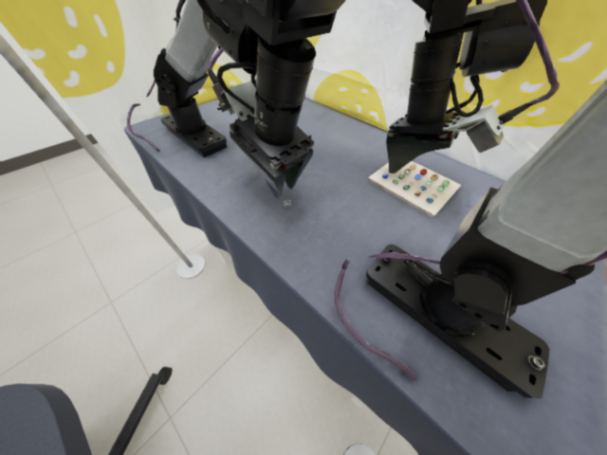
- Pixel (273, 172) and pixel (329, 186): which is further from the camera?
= pixel (329, 186)
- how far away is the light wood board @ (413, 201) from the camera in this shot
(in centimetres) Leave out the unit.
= 39.7
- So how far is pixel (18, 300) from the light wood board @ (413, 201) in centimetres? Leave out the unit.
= 171.7
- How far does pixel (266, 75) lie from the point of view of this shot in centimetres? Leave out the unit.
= 20.7
